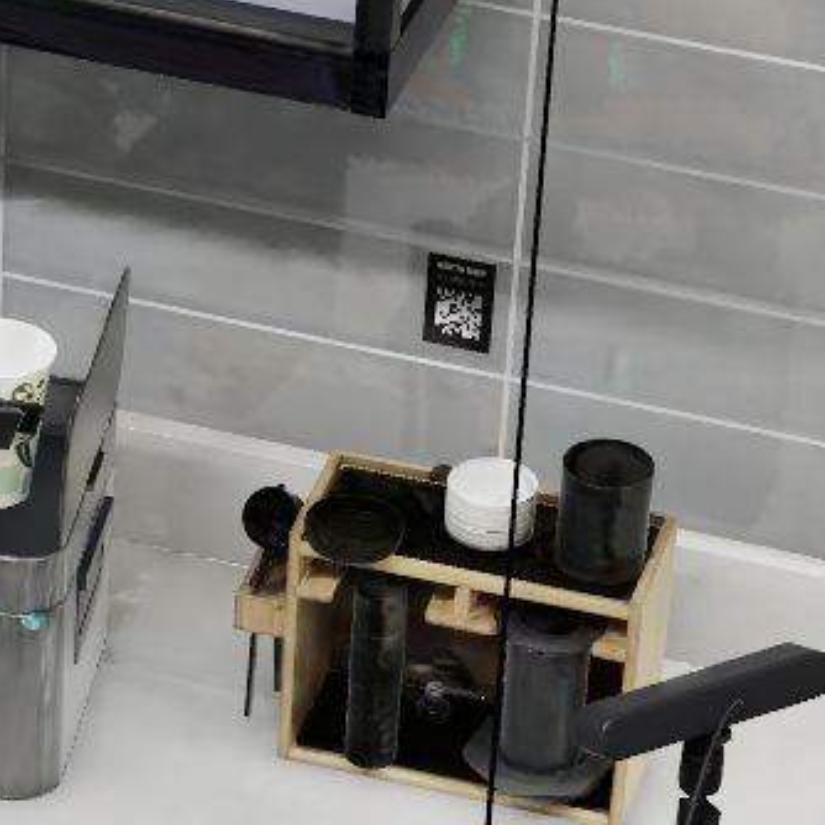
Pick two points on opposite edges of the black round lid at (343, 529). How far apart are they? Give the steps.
Real span ≈ 7.3 cm
Endpoints: (304, 529), (404, 529)
Span in pixels = 404 − 304 = 100 px
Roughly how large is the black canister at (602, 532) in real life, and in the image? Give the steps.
Real span ≈ 10.3 cm
Endpoints: (598, 584), (610, 439)
Span in pixels = √((610 − 598)² + (584 − 439)²) = 145 px
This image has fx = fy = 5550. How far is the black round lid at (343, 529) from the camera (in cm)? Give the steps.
Distance = focal length × real span ÷ span in pixels = 5550 × 7.3 ÷ 100 = 405.1 cm
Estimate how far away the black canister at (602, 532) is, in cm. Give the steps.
Distance = focal length × real span ÷ span in pixels = 5550 × 10.3 ÷ 145 = 394.2 cm
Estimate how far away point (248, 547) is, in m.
4.245
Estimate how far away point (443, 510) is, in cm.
397.9
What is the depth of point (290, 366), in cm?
417.5
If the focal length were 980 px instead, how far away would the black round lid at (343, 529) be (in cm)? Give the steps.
Distance = focal length × real span ÷ span in pixels = 980 × 7.3 ÷ 100 = 71.5 cm
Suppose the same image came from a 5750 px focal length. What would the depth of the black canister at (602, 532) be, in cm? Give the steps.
Distance = focal length × real span ÷ span in pixels = 5750 × 10.3 ÷ 145 = 408.4 cm
